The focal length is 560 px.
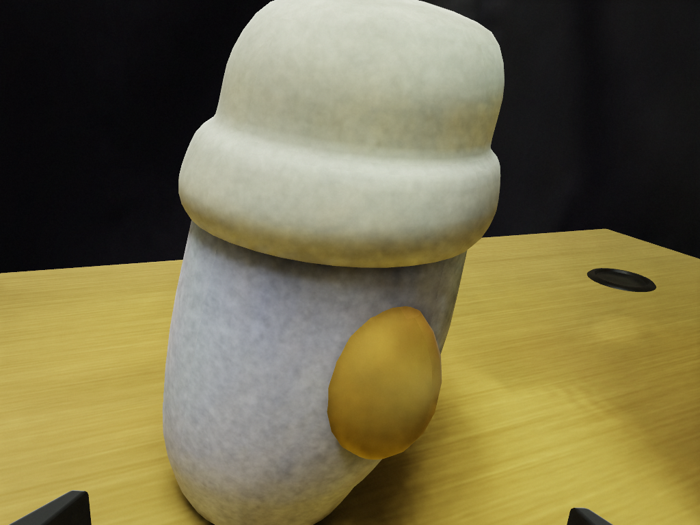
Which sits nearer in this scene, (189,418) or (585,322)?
(189,418)

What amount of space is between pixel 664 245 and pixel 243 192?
25.57 inches

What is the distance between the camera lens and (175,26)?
78.2 centimetres

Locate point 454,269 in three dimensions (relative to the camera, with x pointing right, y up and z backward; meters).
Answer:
(0.034, -0.002, -0.182)

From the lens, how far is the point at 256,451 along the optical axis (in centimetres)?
17.6

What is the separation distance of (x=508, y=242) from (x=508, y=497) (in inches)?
15.91

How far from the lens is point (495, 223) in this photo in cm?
92.8

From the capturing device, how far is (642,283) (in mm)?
500

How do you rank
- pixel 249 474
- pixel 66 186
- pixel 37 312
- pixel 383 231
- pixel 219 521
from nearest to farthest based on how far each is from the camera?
pixel 383 231
pixel 249 474
pixel 219 521
pixel 37 312
pixel 66 186

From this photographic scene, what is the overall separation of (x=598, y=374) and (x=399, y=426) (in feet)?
0.70

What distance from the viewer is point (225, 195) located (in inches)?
6.13

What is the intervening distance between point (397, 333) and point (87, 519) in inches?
3.61

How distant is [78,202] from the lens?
79.9cm

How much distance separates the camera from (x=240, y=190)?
153 mm

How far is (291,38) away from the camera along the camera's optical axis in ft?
0.49

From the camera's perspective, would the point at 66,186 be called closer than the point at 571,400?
No

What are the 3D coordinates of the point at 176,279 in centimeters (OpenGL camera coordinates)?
(-13.5, -1.4, -43.3)
